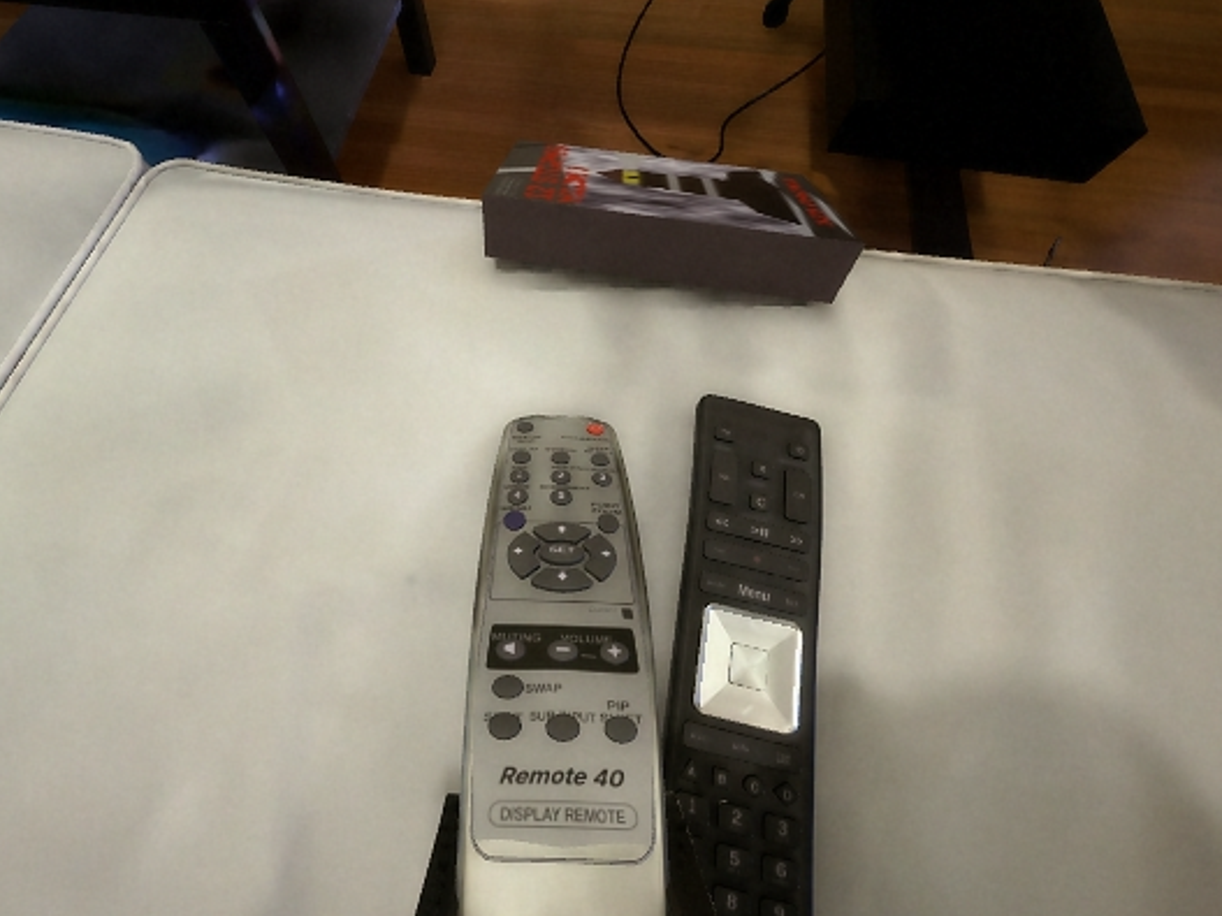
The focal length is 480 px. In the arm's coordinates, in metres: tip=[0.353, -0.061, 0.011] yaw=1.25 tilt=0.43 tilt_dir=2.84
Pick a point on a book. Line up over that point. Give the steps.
Book: at (724, 207)
Going straight down, the gripper lands at: (558, 749)
Gap right in the image ≈ 0.081 m
Gap up in the image ≈ 0.226 m
Image right, in the arm's axes = (cos(yaw), sin(yaw)) = (cos(1.25), sin(1.25)) = (0.315, 0.949)
Image up, in the arm's axes = (-sin(yaw), cos(yaw)) = (-0.949, 0.315)
Move = gap right × image right + gap up × image up = 0.081 × (0.315, 0.949) + 0.226 × (-0.949, 0.315) = (-0.189, 0.148) m
Target = tip + move = (0.353, -0.061) + (-0.189, 0.148) = (0.164, 0.087) m
Distance to move = √((-0.189)² + 0.148²) = 0.240 m
Lined up before moving (within 0.02 m)? 0.240 ≥ 0.02, so no
